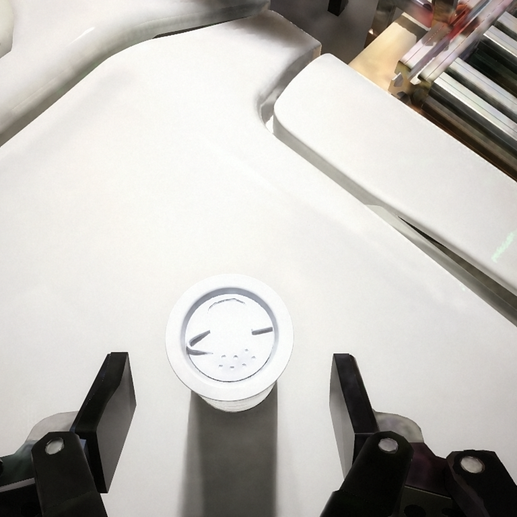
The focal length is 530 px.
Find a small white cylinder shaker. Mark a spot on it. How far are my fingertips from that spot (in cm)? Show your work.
Where the fingertips would meet: at (233, 365), depth ~ 18.1 cm
Small white cylinder shaker: at (215, 344), depth ~ 17.0 cm
Ahead = object depth - fingertip depth = 17.0 - 18.1 = -1.1 cm
Right of the fingertips ~ -0.5 cm
Down from the fingertips ~ -0.9 cm
Distance = sqrt(ahead**2 + right**2 + down**2) = sqrt((-1.1)**2 + (-0.5)**2 + (-0.9)**2) = 1.5 cm
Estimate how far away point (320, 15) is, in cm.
146.9
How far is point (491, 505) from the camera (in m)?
0.11
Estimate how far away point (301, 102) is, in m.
0.34
